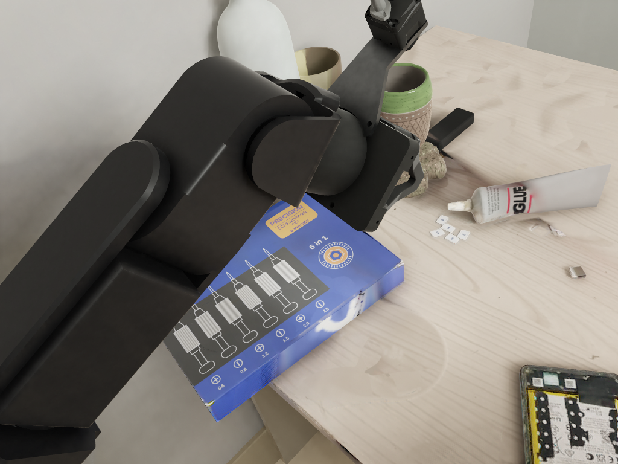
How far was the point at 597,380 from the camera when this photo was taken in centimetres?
39.8

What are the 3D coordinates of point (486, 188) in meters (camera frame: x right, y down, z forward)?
(0.174, -0.042, 0.513)

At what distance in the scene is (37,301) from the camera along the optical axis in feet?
0.81

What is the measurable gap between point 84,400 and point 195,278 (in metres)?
0.09

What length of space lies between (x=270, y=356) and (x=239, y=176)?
21.6 cm

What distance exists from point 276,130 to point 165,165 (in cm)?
5.5

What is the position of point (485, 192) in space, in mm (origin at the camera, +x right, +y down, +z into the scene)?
(172, -38, 509)

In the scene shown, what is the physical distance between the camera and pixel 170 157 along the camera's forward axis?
256 mm

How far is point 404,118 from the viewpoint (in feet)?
1.69

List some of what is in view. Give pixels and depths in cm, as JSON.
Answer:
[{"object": "black rectangular box", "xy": [450, 129], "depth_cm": 62.6}, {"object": "grey glue tube", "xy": [536, 199], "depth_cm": 50.8}]

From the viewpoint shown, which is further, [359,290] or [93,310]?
[359,290]

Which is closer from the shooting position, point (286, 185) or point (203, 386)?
point (286, 185)

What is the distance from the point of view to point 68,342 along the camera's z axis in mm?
248

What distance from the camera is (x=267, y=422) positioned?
974 mm

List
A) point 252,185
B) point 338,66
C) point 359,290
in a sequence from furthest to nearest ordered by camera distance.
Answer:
point 338,66
point 359,290
point 252,185

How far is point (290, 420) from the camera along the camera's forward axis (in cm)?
104.1

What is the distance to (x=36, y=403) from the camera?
258 mm

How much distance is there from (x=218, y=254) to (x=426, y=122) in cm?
32.8
